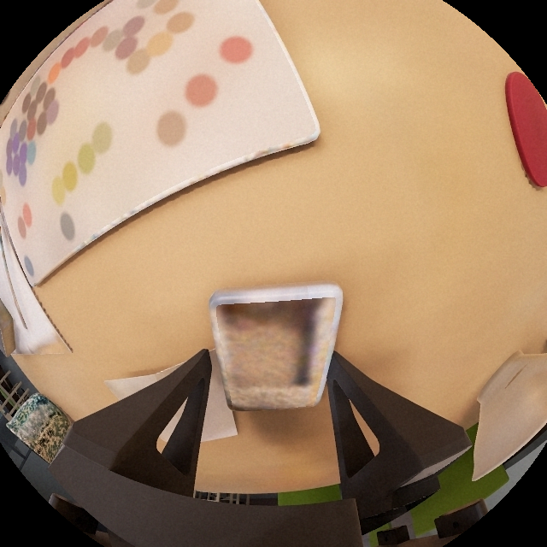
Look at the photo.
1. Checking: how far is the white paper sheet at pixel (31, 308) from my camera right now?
9.9 centimetres
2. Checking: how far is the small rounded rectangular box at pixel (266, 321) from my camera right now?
9.0 centimetres
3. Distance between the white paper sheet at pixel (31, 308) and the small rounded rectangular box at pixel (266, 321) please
19.2 centimetres
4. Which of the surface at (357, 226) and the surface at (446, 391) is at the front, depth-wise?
the surface at (357, 226)
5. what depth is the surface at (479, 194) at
7.7 centimetres
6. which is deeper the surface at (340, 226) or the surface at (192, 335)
the surface at (192, 335)
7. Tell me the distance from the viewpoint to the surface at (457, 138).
6.7 centimetres
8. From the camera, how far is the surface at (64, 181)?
6.6 centimetres
